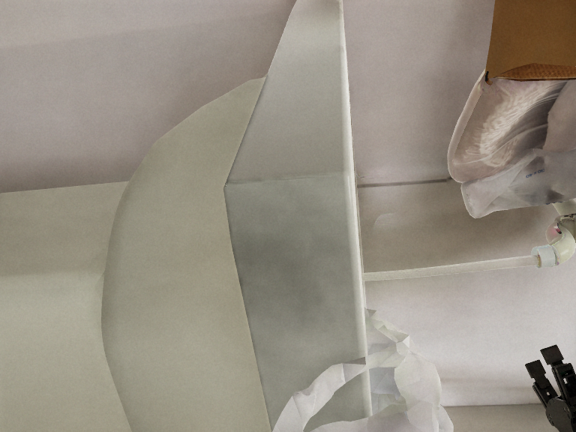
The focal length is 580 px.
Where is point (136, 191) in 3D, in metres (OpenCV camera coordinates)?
(-0.125, -0.020, 0.479)

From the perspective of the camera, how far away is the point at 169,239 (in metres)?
0.424

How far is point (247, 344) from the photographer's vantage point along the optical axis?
32.4cm

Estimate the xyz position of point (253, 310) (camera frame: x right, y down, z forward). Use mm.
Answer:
(-15, 40, 243)

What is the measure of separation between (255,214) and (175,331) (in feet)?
0.646

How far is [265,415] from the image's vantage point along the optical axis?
1.123 feet

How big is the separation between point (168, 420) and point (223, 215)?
0.631 feet

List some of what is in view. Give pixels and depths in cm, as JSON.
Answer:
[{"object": "plastic bag", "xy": [553, 176], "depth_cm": 66.3}]

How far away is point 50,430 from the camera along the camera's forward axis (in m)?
0.605

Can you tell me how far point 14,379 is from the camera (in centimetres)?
57.3

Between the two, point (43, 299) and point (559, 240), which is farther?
point (559, 240)

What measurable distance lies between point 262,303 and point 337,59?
18.0 cm

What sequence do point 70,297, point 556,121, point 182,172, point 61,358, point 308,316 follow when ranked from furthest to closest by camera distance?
1. point 556,121
2. point 61,358
3. point 70,297
4. point 182,172
5. point 308,316

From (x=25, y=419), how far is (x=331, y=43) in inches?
19.30

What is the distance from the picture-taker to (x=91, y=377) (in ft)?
1.848

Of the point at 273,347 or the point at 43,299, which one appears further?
the point at 43,299

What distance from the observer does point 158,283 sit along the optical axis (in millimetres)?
418

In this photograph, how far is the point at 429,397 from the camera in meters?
0.271
